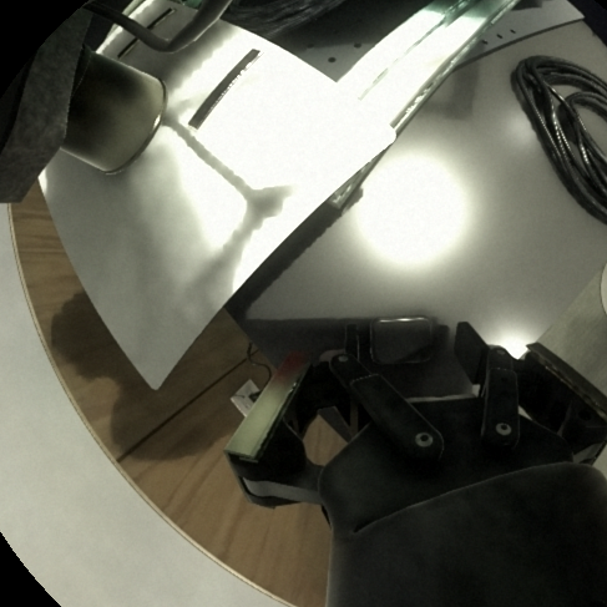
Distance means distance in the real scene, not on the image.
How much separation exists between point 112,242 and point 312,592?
68.0 centimetres

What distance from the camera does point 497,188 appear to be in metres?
0.152

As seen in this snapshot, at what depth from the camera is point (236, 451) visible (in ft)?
0.226

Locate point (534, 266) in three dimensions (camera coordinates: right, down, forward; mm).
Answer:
(167, -30, 153)

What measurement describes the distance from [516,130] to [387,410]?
0.228 meters

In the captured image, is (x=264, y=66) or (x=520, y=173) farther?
(x=520, y=173)

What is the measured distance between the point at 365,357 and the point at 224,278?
107 mm

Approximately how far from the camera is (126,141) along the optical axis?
12.1 cm

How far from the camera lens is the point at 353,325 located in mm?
155

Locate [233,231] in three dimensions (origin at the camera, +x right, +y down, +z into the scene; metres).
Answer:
(-0.035, -0.035, 0.131)

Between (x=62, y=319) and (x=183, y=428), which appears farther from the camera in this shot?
(x=183, y=428)

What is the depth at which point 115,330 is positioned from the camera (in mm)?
158

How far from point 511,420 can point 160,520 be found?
1.576 feet

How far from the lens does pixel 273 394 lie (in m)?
0.094

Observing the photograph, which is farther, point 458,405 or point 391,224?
point 391,224

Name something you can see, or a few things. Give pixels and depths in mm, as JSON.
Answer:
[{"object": "black cable coil", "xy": [551, 133], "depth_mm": 126}, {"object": "small rounded block", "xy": [390, 343], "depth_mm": 172}, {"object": "flat white board", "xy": [150, 258], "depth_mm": 144}]

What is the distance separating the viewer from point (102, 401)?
1.225 ft

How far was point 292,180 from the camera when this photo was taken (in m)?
0.121
